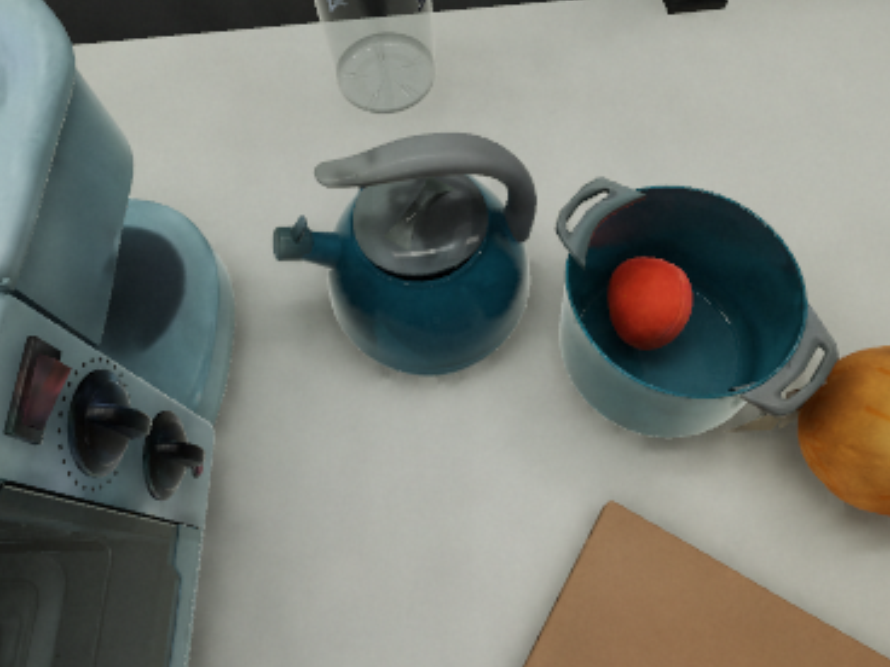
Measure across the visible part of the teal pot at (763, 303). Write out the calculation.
Physical span ≈ 11.8 cm
Edges: (561, 310), (807, 300)
Apparent span = √((807 - 561)² + (310 - 300)²) = 246 px
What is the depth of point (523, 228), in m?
0.359
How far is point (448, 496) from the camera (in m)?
0.366
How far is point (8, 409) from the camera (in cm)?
19.3
